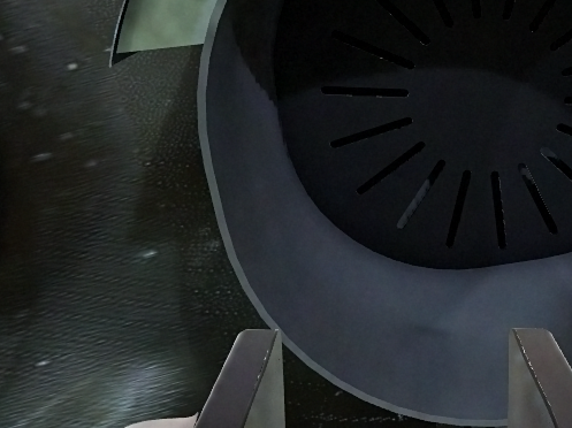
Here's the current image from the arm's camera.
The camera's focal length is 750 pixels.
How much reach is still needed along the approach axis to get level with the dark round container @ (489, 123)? Approx. 21.9 cm
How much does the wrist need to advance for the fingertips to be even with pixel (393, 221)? Approx. 22.5 cm
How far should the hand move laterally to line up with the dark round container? 4.7 cm to the right
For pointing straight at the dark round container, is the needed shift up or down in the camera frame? Up
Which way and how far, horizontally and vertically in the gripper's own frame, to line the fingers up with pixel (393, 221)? 0.3 cm to the right; 2.8 cm down
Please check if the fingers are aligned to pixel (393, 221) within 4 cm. Yes
